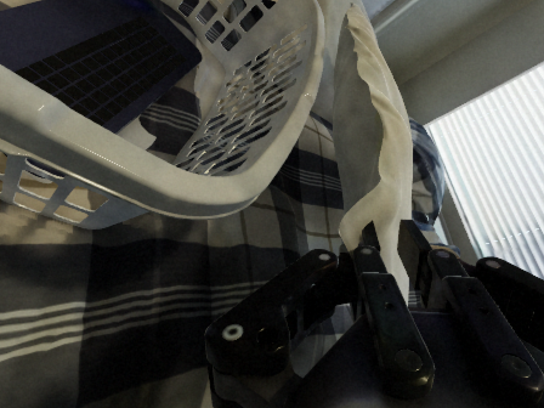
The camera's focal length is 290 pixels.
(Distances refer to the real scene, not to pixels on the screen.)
Going straight from pixel column 517, row 282 to pixel column 254, row 230 covers 452 millimetres.
The distance separating pixel column 400, row 322 and pixel column 374, row 210 is roughly 88 millimetres.
Pixel column 217, row 296 is more remote from the camera than pixel column 400, row 322 by 363 millimetres.
From the lens, pixel column 135, row 385 is about 337 millimetres away.
Between pixel column 254, row 230 and pixel column 517, row 282, the one that lies farther from the camera is pixel column 254, row 230.
Out of pixel column 90, row 327 and pixel column 374, row 210, closest to the camera is pixel column 374, row 210.
The distance of pixel column 90, row 327 from pixel column 217, row 296 is about 145 millimetres.
